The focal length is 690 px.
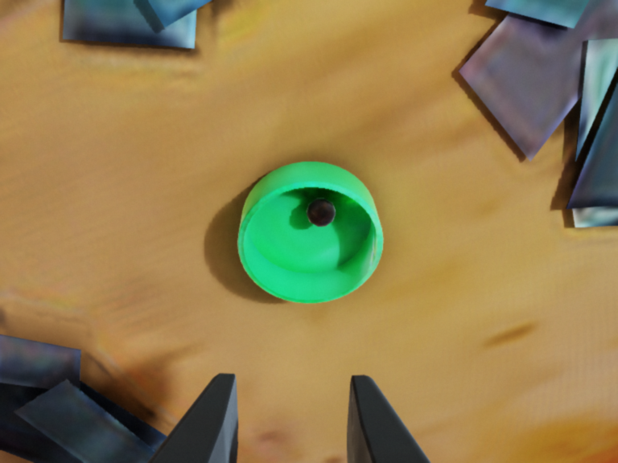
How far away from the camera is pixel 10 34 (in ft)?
0.42

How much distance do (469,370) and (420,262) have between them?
0.04 metres

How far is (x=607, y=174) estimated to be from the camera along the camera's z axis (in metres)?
0.14

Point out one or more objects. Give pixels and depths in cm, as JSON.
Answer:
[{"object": "dark scraps", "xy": [66, 425], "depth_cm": 17.3}, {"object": "dark bead", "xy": [321, 217], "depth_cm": 14.1}, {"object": "green bottle cap", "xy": [324, 268], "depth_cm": 15.6}]

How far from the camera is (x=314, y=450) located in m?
0.19

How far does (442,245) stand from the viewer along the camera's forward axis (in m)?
0.16

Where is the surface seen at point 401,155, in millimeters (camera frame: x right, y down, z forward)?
(19, -16, 144)

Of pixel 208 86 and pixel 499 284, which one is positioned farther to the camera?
pixel 499 284

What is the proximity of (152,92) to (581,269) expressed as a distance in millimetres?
104

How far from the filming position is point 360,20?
0.423 feet

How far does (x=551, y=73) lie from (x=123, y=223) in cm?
9.4

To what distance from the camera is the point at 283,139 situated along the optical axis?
0.14 metres

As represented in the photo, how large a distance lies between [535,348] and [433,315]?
0.03 metres

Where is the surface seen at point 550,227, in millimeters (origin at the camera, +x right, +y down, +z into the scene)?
(54, -1, 154)

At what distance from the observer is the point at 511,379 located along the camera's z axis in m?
0.18

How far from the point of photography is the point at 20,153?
14.1 cm

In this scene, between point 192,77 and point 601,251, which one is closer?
point 192,77
